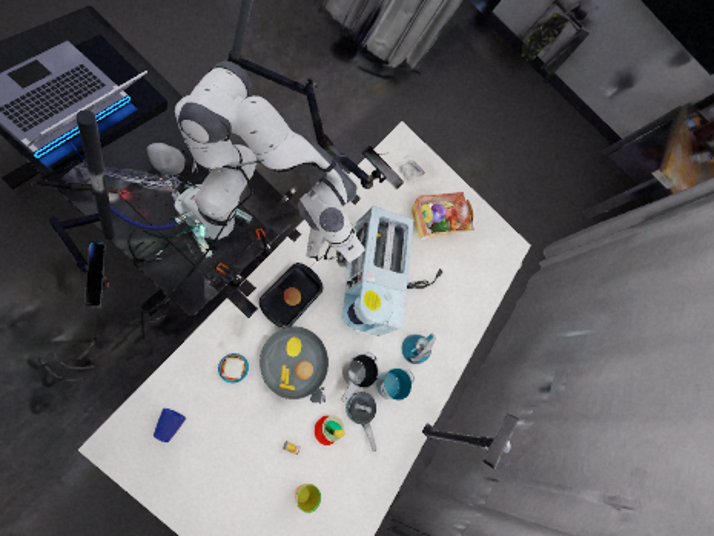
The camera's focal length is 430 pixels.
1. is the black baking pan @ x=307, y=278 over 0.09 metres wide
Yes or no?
Yes.
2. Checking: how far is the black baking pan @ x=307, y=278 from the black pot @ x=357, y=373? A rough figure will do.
0.4 metres.
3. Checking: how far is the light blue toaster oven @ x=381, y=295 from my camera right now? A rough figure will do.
1.5 metres.
